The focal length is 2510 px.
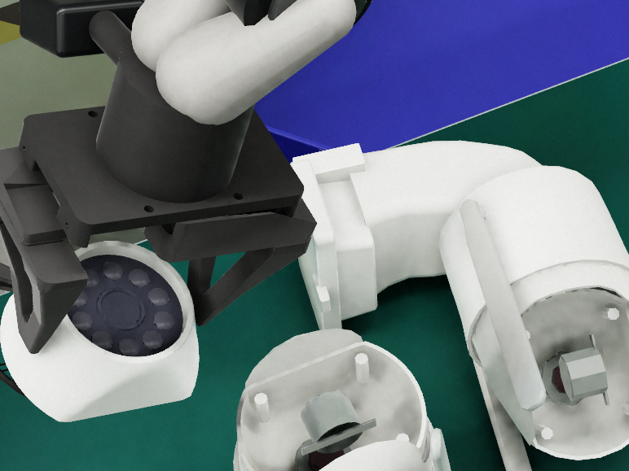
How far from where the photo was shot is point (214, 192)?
3.288ft

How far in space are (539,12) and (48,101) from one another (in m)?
0.765

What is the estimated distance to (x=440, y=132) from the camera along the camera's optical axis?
57.47 inches

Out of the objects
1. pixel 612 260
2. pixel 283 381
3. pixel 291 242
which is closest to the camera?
pixel 291 242

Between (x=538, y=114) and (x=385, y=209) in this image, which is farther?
(x=538, y=114)

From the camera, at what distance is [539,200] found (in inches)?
51.80

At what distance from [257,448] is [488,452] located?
182mm

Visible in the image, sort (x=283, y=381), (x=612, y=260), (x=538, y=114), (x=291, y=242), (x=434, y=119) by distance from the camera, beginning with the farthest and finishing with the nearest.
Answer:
(x=434, y=119), (x=538, y=114), (x=612, y=260), (x=283, y=381), (x=291, y=242)

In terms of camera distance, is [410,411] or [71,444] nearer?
[410,411]

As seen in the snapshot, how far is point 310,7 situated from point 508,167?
1.446ft

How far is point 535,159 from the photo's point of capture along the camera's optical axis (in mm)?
1445

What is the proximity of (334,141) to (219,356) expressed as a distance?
39.7 cm

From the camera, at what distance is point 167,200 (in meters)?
0.993

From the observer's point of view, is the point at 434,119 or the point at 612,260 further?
the point at 434,119

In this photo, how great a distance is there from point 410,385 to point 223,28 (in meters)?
0.299

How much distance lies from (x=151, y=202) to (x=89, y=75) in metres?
1.482

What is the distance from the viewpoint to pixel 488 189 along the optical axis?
1.328 m

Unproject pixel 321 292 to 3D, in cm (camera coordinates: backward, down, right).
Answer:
(-133.7, 3.0, 0.4)

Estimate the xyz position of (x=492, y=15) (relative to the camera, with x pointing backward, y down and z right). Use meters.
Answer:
(-1.806, -0.158, 0.128)

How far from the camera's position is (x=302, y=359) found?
119.7 cm

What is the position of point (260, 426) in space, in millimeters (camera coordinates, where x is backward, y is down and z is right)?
(-1213, 92, -26)

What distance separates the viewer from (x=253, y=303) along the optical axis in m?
1.404

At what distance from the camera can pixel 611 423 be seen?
132.7cm
